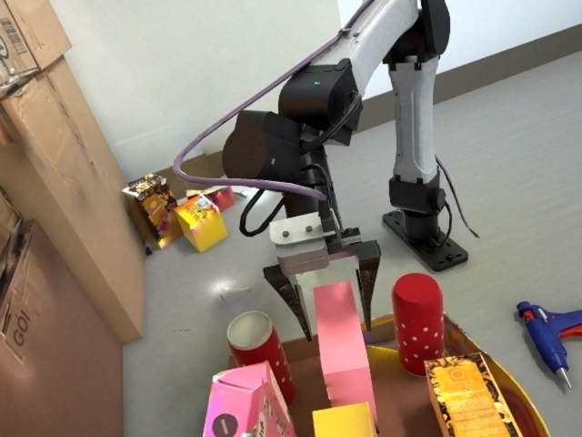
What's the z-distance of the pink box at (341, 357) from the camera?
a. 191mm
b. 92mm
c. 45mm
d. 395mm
d
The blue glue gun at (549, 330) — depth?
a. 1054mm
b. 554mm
b
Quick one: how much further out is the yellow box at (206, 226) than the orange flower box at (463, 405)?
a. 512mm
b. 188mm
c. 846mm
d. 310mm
a
